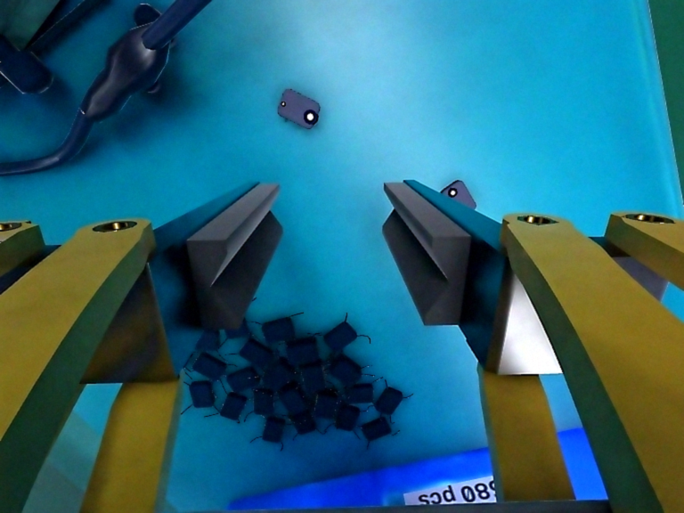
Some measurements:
> What's the straight distance from the small dark block at 306,118 over to the dark electronic component at 341,370 in millimeters?
143
> Please tell me the depth of the small dark block at 306,118 as seen from the camera. Answer in millimeters.
158
> between the spot at pixel 356,497 and the black cable at 126,69 which is further from camera
spot at pixel 356,497
> Depth to the dark electronic component at 341,370, please. Answer in millimeters.
201
> What's the distance from my viewpoint to the spot at pixel 32,502 in millimeters?
246
> What is the depth value of the spot at pixel 179,473 in millimeters?
237
> How far would I have to move to get from the black cable at 126,69 to the spot at pixel 179,473 in a straight line in millimeters?
255
> The spot at pixel 561,94 and the spot at pixel 356,497: distance in millimeters?
270
